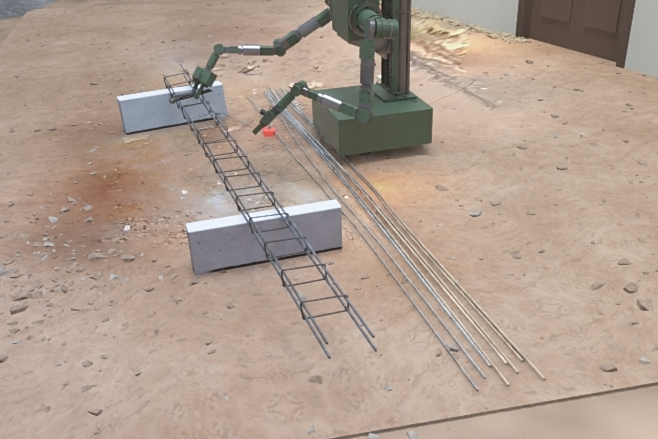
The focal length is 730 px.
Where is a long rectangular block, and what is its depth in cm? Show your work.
Pixel: (223, 251)
Opposite edges: (222, 218), (231, 268)
Size in pixels = sqrt((231 - 222)^2 + (268 - 218)^2) = 51 px
True size: about 20.4 cm
Depth = focal length * true size / size in pixels = 730 * 20.4 / 51 = 292.0 cm
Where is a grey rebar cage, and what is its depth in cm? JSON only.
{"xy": [287, 287], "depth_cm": 237.5}
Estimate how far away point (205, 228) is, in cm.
274.7
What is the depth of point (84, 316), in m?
2.593
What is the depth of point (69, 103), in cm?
462.8
